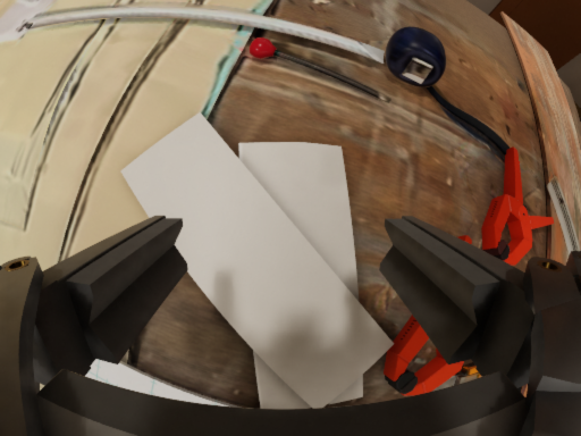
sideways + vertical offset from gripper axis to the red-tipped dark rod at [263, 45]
2.0 centimeters to the left; 13.8 centimeters up.

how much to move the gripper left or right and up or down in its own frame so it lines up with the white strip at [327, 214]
3.3 centimeters to the right; 1.3 centimeters down.

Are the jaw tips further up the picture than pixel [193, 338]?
Yes.

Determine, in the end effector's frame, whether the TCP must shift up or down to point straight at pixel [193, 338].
Down.

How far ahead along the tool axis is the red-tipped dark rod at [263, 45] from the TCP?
About 14.4 centimeters.

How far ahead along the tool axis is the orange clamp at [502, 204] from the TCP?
About 10.7 centimeters.

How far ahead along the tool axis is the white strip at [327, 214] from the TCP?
About 9.7 centimeters.

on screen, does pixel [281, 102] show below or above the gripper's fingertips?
Above.

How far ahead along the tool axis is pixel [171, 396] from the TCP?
About 1.9 centimeters.

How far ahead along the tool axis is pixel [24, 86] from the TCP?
About 11.9 centimeters.

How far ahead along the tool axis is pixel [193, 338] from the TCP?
About 5.0 centimeters.

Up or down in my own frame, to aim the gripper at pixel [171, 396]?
Down.

